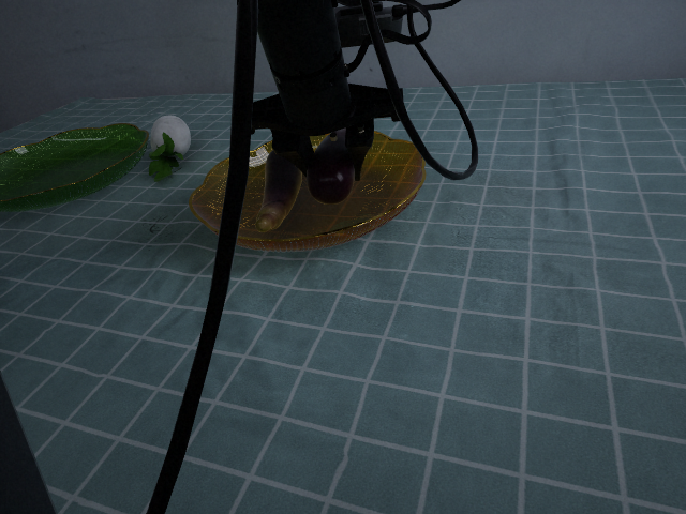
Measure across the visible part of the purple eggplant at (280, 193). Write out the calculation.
Real size ≈ 3.5 cm
Endpoints: (263, 190), (296, 196)
Apparent size = sqrt((296 - 263)^2 + (196 - 190)^2) = 34 px
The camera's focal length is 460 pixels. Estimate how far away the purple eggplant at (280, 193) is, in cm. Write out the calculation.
Distance from the camera = focal length * real size / apparent size = 460 * 3.5 / 34 = 47.4 cm
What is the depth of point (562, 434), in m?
0.255
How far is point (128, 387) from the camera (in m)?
0.328
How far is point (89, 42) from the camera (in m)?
1.004
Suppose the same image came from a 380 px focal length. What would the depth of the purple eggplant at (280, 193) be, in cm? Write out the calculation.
Distance from the camera = focal length * real size / apparent size = 380 * 3.5 / 34 = 39.1 cm
